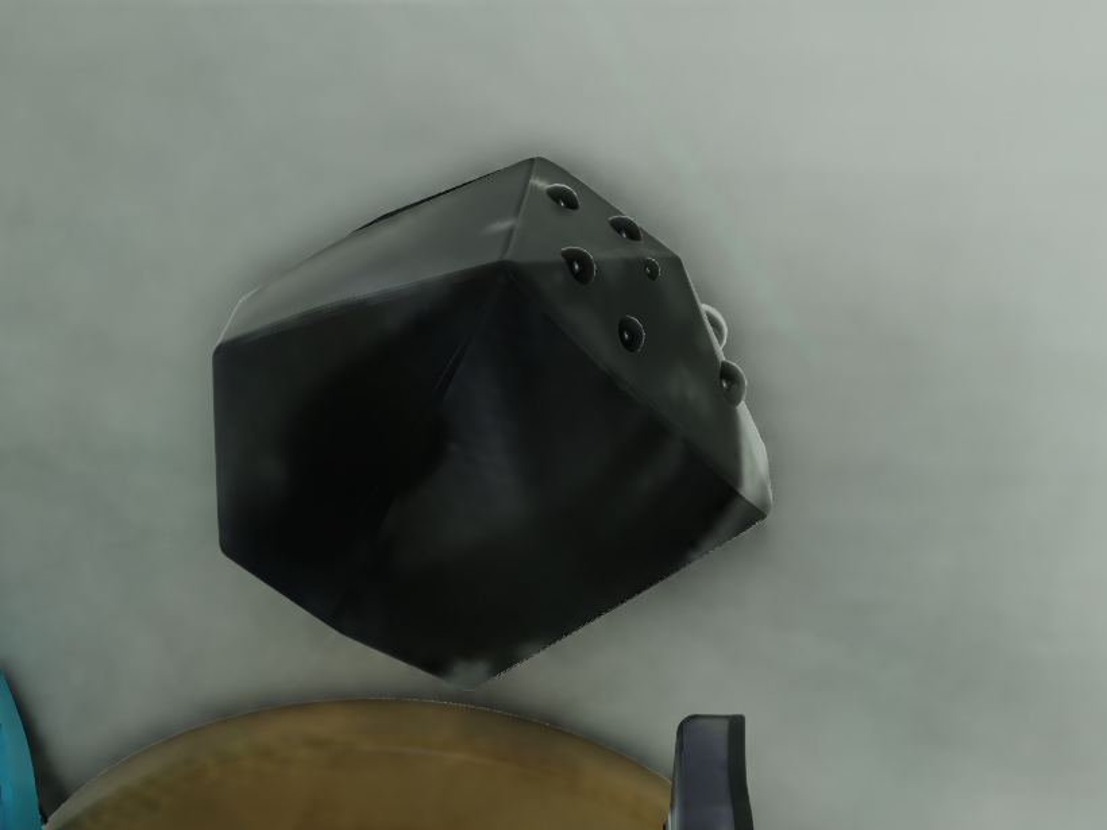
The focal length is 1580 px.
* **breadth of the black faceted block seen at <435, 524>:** 7.4 centimeters.
